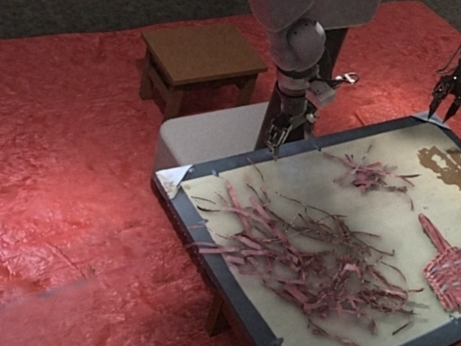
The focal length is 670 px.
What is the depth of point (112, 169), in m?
2.138
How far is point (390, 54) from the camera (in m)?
3.129
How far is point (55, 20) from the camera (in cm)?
262.4
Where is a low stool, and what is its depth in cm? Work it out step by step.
Location: (224, 59)
Edges: (141, 78), (268, 66)
Span in pixels = √((268 - 141)² + (78 - 66)²) = 128 px
Real span ≈ 45.4 cm
Distance from the camera = focal length · real span / span in pixels = 670 · 45.4 / 128 = 237.6 cm
